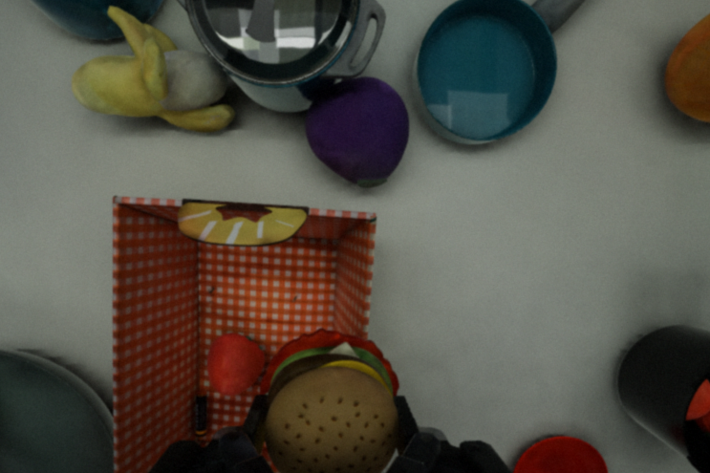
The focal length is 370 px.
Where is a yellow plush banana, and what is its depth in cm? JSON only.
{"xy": [182, 80], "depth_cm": 28.2}
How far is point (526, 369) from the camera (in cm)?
36.8
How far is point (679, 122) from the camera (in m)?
0.33
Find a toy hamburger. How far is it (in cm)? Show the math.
Position in the image: (322, 378)
Endpoints: (265, 405), (396, 407)
Apparent size = √((396 - 265)² + (407 - 405)²) = 131 px
Real size ≈ 6.6 cm
Distance = focal length · real size / apparent size = 370 · 6.6 / 131 = 18.6 cm
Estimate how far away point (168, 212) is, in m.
0.27
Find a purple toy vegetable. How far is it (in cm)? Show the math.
Position in the image: (354, 111)
Endpoints: (317, 96), (402, 157)
Apparent size = √((402 - 317)² + (157 - 96)²) = 105 px
Real size ≈ 8.2 cm
Distance = focal length · real size / apparent size = 370 · 8.2 / 105 = 28.9 cm
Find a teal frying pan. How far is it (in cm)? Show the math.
Position in the image: (469, 53)
Endpoints: (454, 2), (557, 60)
Apparent size = √((557 - 454)² + (60 - 2)²) = 118 px
Real size ≈ 9.5 cm
Distance = focal length · real size / apparent size = 370 · 9.5 / 118 = 29.8 cm
